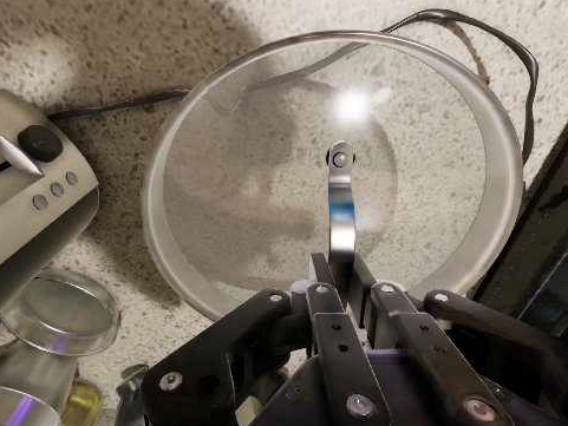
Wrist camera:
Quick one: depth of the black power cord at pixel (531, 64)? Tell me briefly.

22.6 centimetres from the camera.

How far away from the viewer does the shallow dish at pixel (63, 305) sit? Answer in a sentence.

I'd estimate 38.3 centimetres.

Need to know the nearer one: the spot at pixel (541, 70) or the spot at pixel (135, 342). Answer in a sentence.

The spot at pixel (541, 70) is nearer the lens.

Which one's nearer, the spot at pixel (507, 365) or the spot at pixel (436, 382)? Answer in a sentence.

The spot at pixel (436, 382) sits closer.

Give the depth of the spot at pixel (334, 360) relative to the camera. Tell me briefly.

Around 8.0 centimetres.

